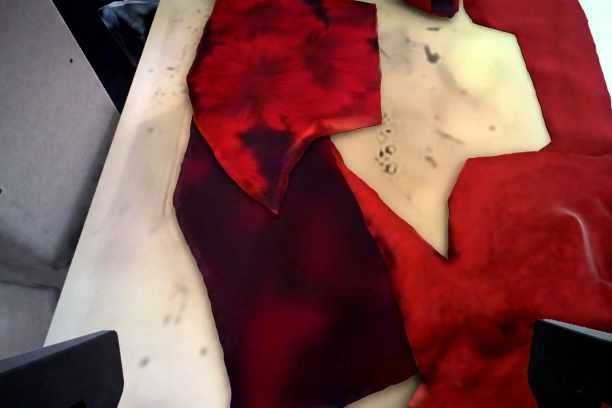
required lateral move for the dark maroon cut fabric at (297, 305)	left
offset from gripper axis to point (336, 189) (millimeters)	18 to the right / 48 down
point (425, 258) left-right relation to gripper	right
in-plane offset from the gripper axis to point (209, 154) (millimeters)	108 to the left / 19 down
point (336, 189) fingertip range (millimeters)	341
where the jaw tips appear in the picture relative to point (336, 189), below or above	below
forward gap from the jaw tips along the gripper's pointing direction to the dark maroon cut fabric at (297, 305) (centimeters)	26
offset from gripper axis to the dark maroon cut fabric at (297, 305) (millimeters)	18 to the left / 131 down
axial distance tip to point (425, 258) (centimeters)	29
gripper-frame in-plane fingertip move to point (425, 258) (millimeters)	96 to the right / 99 down
